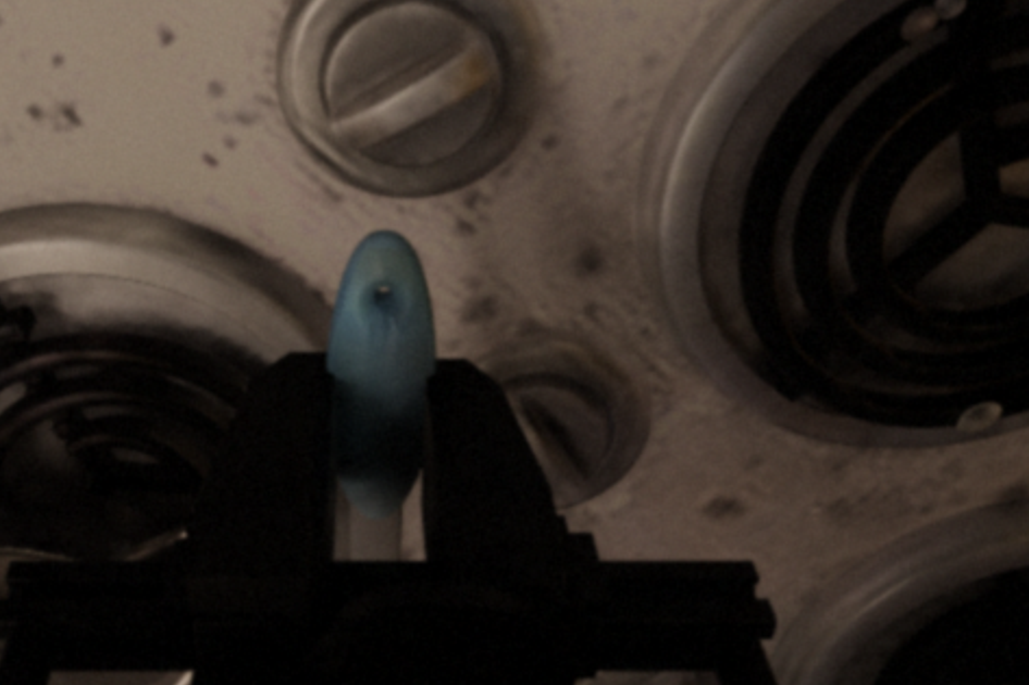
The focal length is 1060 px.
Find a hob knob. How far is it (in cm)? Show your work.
Position in the image: (416, 55)
Endpoints: (321, 79), (498, 79)
Span in pixels = 498 - 321 = 177 px
True span: about 3.4 cm
Distance = focal length * true span / span in pixels = 1060 * 3.4 / 177 = 20.4 cm
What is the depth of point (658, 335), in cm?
24.8
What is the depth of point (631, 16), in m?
0.209
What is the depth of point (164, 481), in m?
0.256
